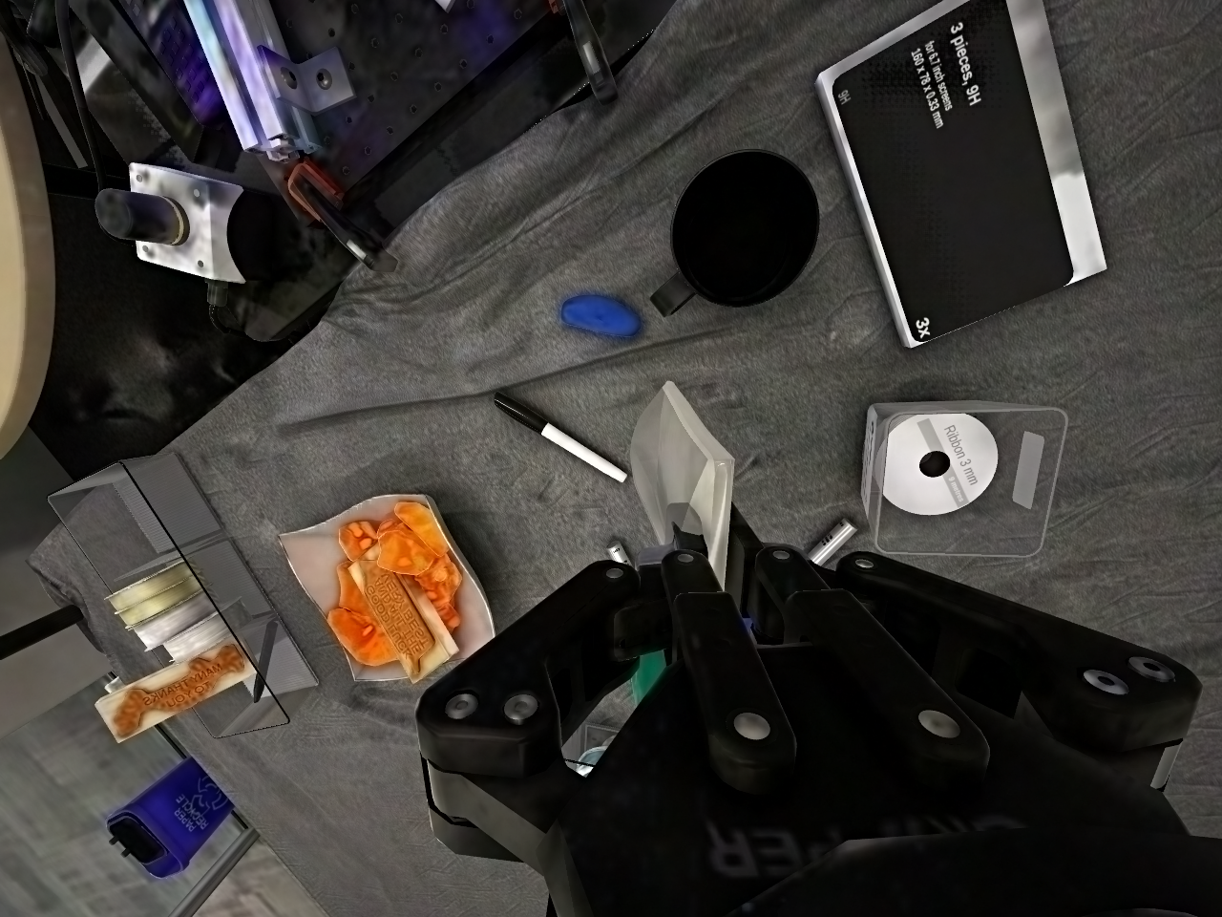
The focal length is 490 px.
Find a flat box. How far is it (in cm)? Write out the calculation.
Location: (956, 186)
Opposite edges: (919, 15), (1017, 305)
Span in the image = sqrt((1017 - 919)^2 + (305 - 15)^2) = 306 px
Physical span: about 19.2 cm
Depth = focal length * physical span / span in the image = 490 * 19.2 / 306 = 30.7 cm
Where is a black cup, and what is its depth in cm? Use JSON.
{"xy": [759, 221], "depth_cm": 34.4}
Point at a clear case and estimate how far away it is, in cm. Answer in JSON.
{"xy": [134, 534], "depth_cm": 58.0}
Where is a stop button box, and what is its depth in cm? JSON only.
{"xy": [173, 229], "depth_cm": 38.7}
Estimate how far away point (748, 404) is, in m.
0.412
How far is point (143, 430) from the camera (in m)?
1.493
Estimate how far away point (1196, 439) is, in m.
0.361
